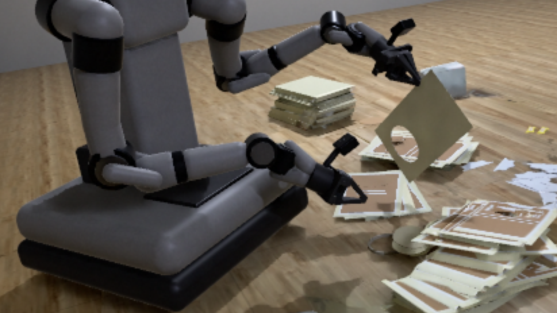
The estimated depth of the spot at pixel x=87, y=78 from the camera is 4 feet.
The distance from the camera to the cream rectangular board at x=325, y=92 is 7 feet.
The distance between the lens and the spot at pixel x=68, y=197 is 5 feet.
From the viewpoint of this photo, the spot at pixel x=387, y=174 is 6 feet away.
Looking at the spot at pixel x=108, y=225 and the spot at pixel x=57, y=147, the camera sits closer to the spot at pixel x=108, y=225.
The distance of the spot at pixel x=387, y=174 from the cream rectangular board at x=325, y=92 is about 2 feet.
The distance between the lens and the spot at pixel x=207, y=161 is 4 feet.
